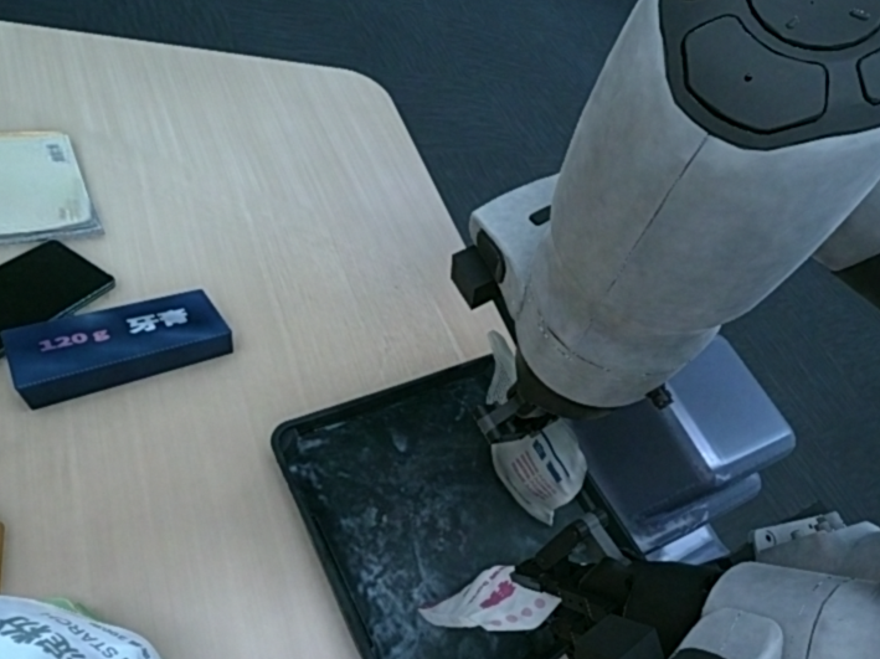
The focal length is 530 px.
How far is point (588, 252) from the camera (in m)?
0.18
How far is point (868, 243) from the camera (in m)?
0.20
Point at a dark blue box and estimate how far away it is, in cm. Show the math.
Location: (158, 329)
Edges: (110, 307), (128, 383)
Apparent size = sqrt((128 - 110)^2 + (383 - 307)^2) = 78 px
Physical size: about 6.5 cm
Distance from the camera = focal length * physical size / apparent size = 530 * 6.5 / 78 = 44.2 cm
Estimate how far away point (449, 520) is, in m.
0.49
